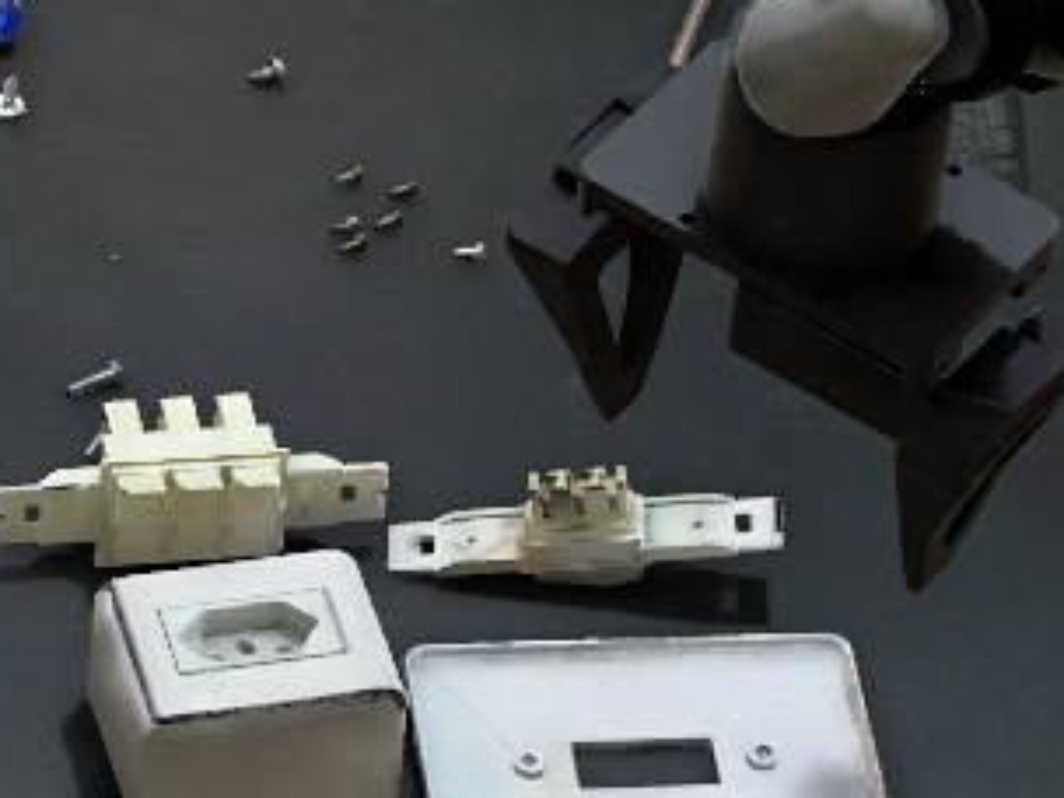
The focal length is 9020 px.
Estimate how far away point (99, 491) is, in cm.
235.4
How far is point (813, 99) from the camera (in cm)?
210.6
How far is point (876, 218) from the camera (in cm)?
214.5
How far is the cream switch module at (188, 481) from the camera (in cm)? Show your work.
Real size ≈ 4.3 cm
Opposite edges: (183, 399), (194, 559)
Apparent size = sqrt((194 - 183)^2 + (559 - 399)^2) = 160 px
Depth = focal length * real size / apparent size = 9020 * 4.3 / 160 = 242.4 cm
